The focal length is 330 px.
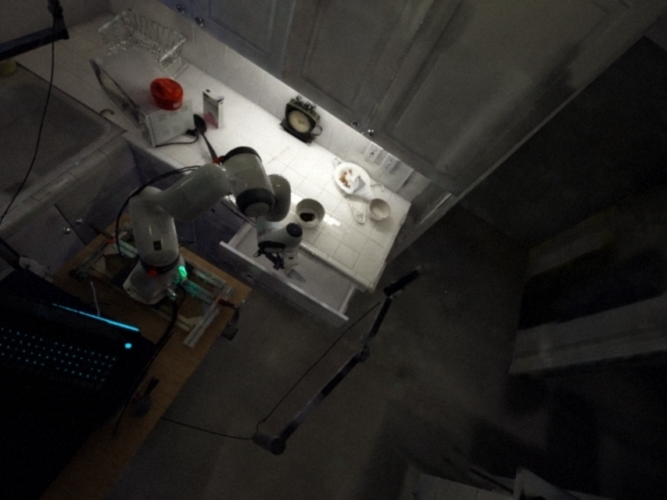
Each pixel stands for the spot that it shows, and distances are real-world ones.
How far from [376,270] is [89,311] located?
1.128 m

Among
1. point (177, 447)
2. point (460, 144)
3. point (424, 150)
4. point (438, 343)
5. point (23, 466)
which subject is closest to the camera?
point (23, 466)

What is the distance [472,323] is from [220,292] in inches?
88.33

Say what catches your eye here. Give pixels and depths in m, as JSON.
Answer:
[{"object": "white dish rack", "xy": [163, 56], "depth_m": 1.600}, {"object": "toaster oven", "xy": [149, 120], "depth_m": 1.405}, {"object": "laptop", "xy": [21, 333], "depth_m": 0.928}]

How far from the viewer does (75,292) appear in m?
1.217

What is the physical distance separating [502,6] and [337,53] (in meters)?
0.504

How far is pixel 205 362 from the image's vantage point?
2066mm

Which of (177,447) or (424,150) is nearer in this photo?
(424,150)

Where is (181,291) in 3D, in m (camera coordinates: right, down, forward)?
(-0.600, 0.162, 1.333)

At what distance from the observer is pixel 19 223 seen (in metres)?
1.268

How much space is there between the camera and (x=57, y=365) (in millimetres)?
922

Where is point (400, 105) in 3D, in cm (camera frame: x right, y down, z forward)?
(23.8, -50.6, 115.1)

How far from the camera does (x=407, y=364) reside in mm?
2455

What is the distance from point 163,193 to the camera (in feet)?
3.067

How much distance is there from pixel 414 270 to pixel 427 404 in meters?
1.743

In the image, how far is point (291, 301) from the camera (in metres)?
2.203

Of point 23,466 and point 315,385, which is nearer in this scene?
point 23,466

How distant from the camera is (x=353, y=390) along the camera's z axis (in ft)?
7.405
